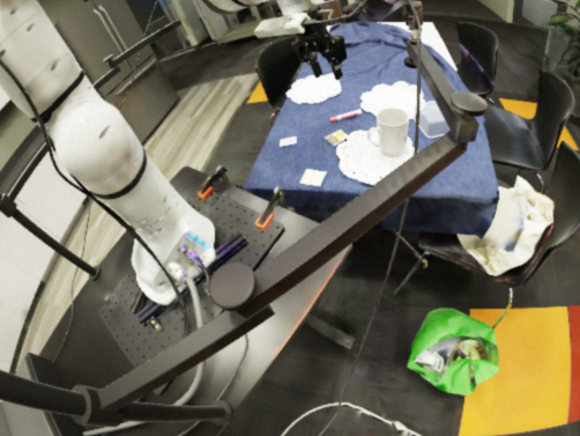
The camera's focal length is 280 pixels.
What's the depth to pixel (312, 318)? Use centimeters.
123 cm

The green bag at (453, 359) is how far from the camera? Use centimeters.
88 cm

Next: the white doily at (311, 86) or the chair at (572, 207), which is closer to the camera?
the chair

From the viewpoint of this shot, is pixel (461, 248) under 40 cm away?
no

